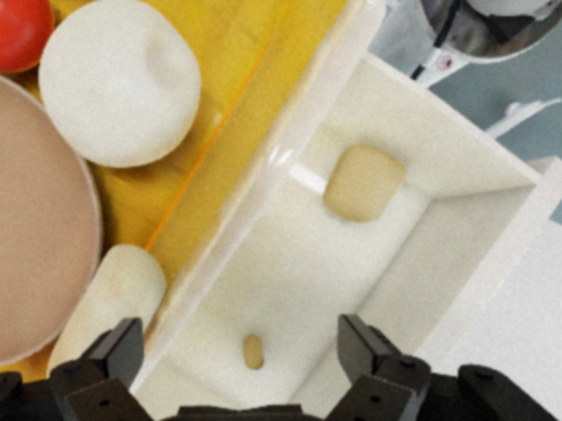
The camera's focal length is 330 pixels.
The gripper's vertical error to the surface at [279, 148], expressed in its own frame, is nine centimetres up.
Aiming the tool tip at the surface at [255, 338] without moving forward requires two centimetres to the right and eleven centimetres down.
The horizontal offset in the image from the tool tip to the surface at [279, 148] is three centimetres to the right.
